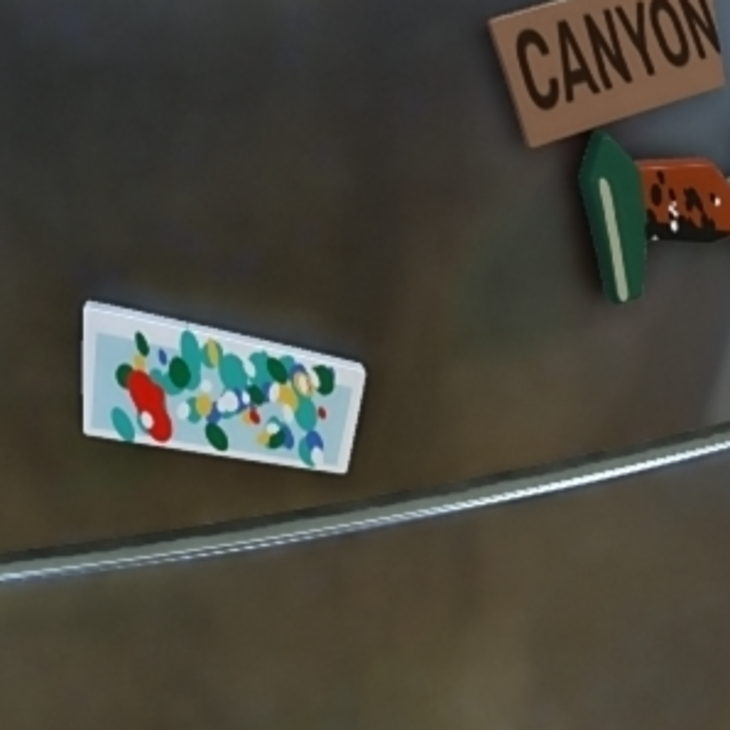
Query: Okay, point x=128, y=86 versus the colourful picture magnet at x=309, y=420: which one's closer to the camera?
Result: point x=128, y=86
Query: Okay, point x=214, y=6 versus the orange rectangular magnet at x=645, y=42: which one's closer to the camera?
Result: point x=214, y=6
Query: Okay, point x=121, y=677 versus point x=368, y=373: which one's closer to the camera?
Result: point x=368, y=373
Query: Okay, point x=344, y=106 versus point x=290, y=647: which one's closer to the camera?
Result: point x=344, y=106
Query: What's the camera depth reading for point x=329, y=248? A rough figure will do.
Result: about 23 centimetres
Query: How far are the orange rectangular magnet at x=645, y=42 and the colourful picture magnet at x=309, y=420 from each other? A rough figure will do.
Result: about 17 centimetres
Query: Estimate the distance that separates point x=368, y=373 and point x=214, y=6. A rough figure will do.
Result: about 13 centimetres
